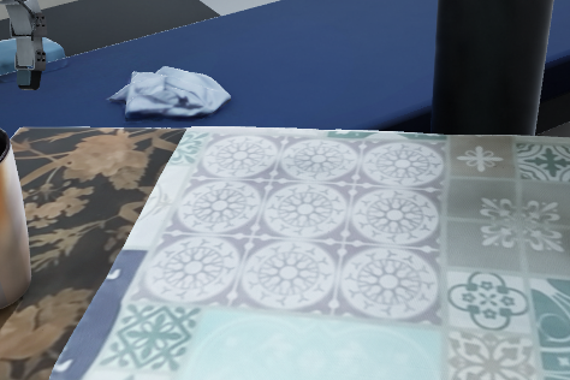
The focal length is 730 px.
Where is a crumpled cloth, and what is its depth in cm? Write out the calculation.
Pixel: (191, 94)
Edges: (113, 95), (224, 90)
Span in pixels = √((224 − 113)² + (95 − 90)²) = 111 px
Actual span ≈ 26.6 cm
Distance from the camera = focal length × actual span ÷ span in pixels = 730 × 26.6 ÷ 111 = 174.9 cm
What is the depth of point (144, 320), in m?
0.55
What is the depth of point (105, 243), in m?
0.63
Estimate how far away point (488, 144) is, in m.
0.71
